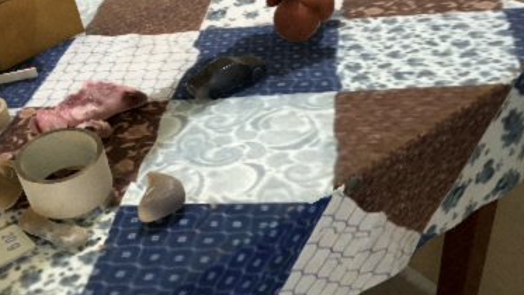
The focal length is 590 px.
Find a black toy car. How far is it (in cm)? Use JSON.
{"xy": [222, 70], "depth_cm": 71.2}
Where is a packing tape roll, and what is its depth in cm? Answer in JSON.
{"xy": [59, 146], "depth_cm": 61.4}
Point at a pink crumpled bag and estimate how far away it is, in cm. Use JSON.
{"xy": [83, 104], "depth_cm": 70.7}
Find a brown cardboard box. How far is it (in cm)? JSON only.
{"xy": [38, 13], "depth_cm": 87.1}
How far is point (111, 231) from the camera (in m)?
0.57
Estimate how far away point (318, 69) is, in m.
0.74
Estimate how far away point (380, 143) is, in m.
0.61
